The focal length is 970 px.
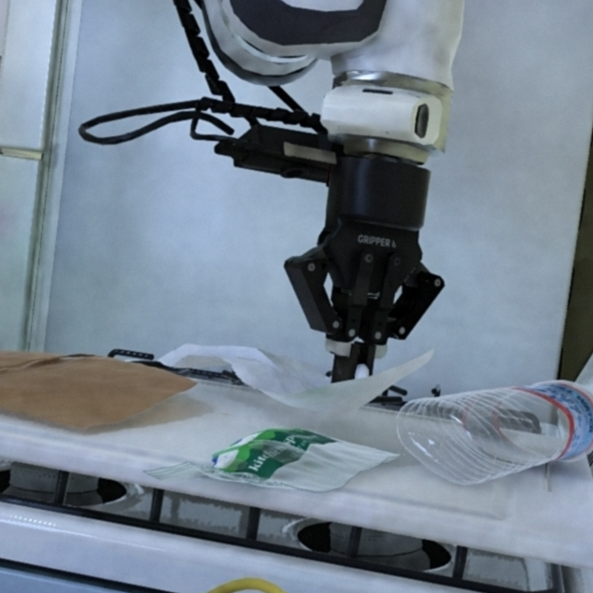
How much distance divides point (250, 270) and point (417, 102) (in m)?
0.56

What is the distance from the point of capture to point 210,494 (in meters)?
0.51

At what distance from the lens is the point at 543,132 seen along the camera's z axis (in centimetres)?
110.4

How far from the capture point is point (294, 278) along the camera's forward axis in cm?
69.6

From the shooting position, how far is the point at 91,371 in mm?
688

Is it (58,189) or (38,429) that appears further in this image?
(58,189)

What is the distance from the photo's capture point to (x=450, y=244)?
1.13 m

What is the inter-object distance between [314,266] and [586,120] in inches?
21.64

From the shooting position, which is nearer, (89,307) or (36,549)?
(36,549)

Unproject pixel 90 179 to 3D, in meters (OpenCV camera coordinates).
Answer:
(-0.257, -0.145, 1.211)

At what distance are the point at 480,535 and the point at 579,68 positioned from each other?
758mm

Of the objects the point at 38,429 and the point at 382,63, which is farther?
the point at 382,63

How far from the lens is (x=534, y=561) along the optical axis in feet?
2.04

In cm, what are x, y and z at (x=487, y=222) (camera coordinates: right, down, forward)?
(22.2, -8.6, 111.9)

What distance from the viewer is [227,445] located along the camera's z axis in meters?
0.58

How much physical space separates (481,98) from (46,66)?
53.8 cm

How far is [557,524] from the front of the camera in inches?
19.50
